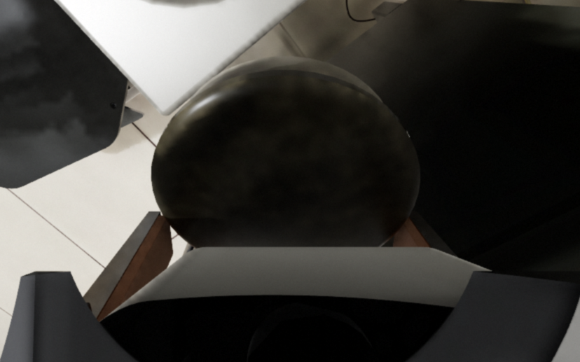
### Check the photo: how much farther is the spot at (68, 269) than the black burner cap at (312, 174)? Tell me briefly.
Close to 124.1 cm.

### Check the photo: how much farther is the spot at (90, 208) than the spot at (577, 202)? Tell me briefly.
Close to 100.8 cm.

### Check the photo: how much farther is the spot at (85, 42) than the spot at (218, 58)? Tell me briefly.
Close to 46.7 cm.

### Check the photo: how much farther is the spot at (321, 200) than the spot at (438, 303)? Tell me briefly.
Close to 8.5 cm.

